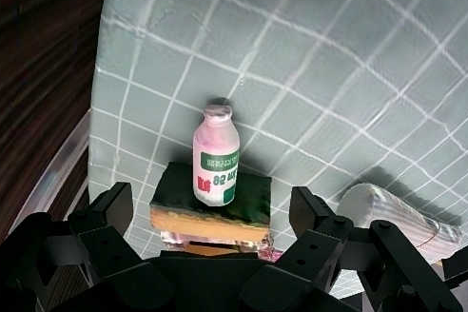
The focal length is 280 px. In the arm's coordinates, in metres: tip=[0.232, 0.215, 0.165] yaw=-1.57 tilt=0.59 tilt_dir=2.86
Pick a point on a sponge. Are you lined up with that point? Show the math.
Sponge: pixel (177, 214)
Spot straight below the gripper: (235, 101)
Error right in the picture: about -0.036 m
Error up in the picture: about -0.081 m
Picture right, in the arm's axes = (cos(yaw), sin(yaw)) = (cos(-1.57), sin(-1.57)) = (0.001, -1.000)
Picture up, in the arm's axes = (-sin(yaw), cos(yaw)) = (1.000, 0.001)
Move = error right * picture right + error up * picture up = -0.036 * (0.001, -1.000) + (-0.081) * (1.000, 0.001) = (-0.081, 0.036) m
Goal = tip + move = (0.232, 0.215) + (-0.081, 0.036) = (0.151, 0.251) m
Length of the move = sqrt((-0.081)^2 + 0.036^2) = 0.089 m
Lined up (within 0.02 m)? 0.089 >= 0.02, so no
